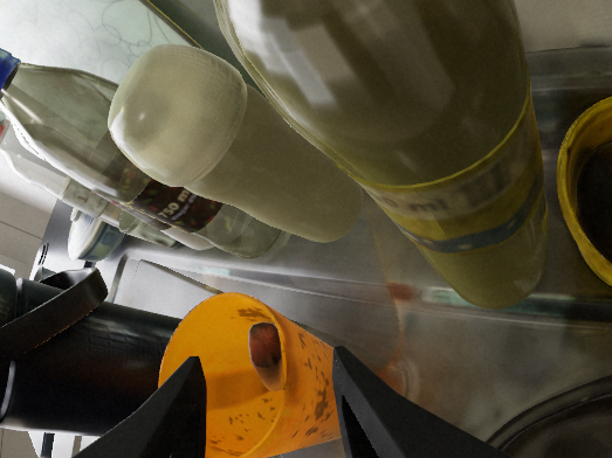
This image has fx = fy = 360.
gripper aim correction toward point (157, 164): left: 49 mm, up: 44 mm
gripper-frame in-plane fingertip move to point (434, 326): right: 108 mm, down: 60 mm
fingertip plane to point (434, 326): 82 mm
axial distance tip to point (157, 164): 85 mm
